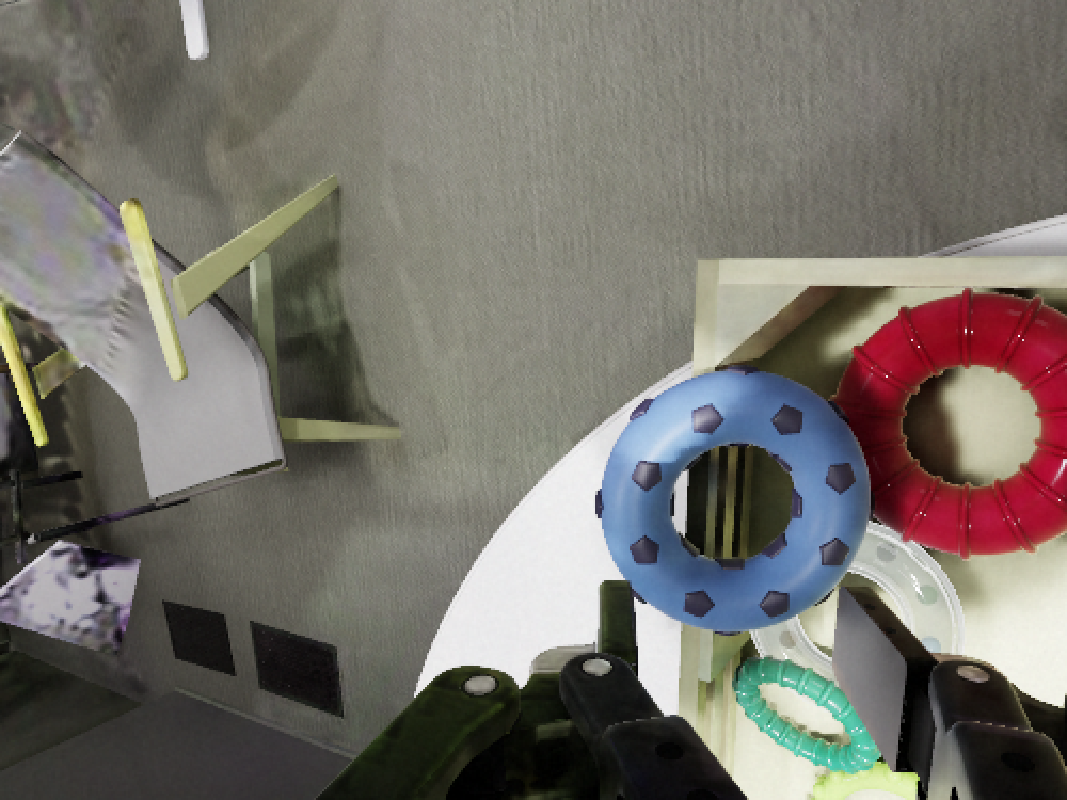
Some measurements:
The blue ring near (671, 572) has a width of 9.2 centimeters.
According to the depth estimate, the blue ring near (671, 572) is 25.6 centimeters from the camera.
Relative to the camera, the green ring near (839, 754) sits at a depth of 30.2 centimeters.
